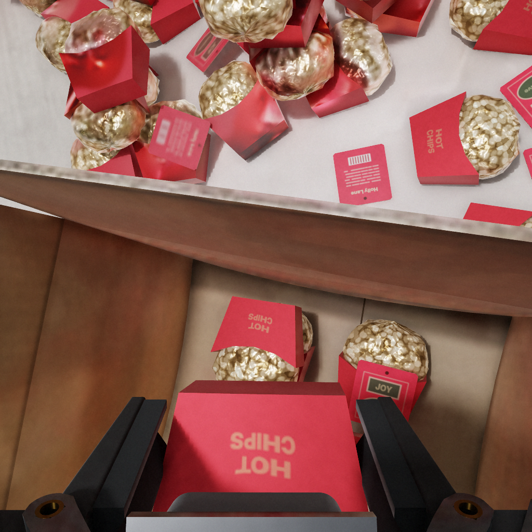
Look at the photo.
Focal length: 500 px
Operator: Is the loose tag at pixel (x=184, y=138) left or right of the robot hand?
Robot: Left.
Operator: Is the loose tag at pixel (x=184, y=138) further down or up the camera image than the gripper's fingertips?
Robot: Up.
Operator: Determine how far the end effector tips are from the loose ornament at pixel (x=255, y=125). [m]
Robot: 0.366m.
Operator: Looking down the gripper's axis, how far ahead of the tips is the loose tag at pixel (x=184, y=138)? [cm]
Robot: 35.6cm.
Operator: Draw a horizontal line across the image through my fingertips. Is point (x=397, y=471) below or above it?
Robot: Below.
